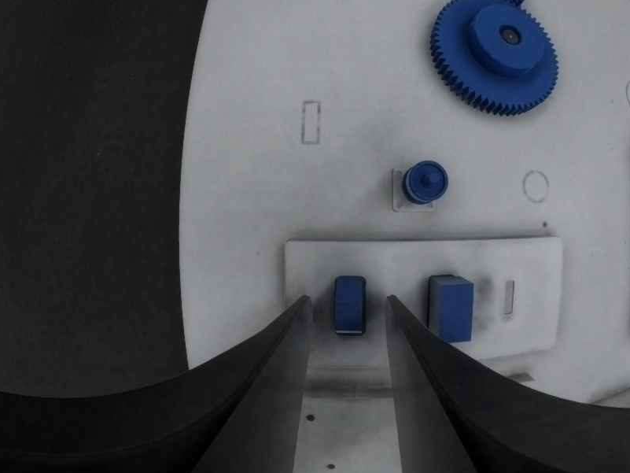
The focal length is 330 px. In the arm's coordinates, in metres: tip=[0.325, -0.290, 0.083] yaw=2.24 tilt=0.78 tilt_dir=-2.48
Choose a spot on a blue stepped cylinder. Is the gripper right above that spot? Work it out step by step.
Blue stepped cylinder: at (415, 182)
Where the gripper would land: (349, 293)
Gap right in the image ≈ 0.023 m
Gap up in the image ≈ 0.042 m
Image right, in the arm's axes = (cos(yaw), sin(yaw)) = (cos(2.24), sin(2.24)) = (-0.620, 0.784)
Image up, in the arm's axes = (-sin(yaw), cos(yaw)) = (-0.784, -0.620)
Move = gap right × image right + gap up × image up = 0.023 × (-0.620, 0.784) + 0.042 × (-0.784, -0.620) = (-0.047, -0.008) m
Target = tip + move = (0.325, -0.290) + (-0.047, -0.008) = (0.278, -0.298) m
Length of the move = √((-0.047)² + (-0.008)²) = 0.048 m
Lined up (within 0.02 m)? 0.048 ≥ 0.02, so no
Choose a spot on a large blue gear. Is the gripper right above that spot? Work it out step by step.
Large blue gear: at (530, 62)
Where the gripper would land: (349, 293)
Gap right in the image ≈ 0.075 m
Gap up in the image ≈ 0.093 m
Image right, in the arm's axes = (cos(yaw), sin(yaw)) = (cos(2.24), sin(2.24)) = (-0.620, 0.784)
Image up, in the arm's axes = (-sin(yaw), cos(yaw)) = (-0.784, -0.620)
Move = gap right × image right + gap up × image up = 0.075 × (-0.620, 0.784) + 0.093 × (-0.784, -0.620) = (-0.119, 0.001) m
Target = tip + move = (0.325, -0.290) + (-0.119, 0.001) = (0.206, -0.289) m
Length of the move = √((-0.119)² + 0.001²) = 0.119 m
Lined up (within 0.02 m)? 0.119 ≥ 0.02, so no
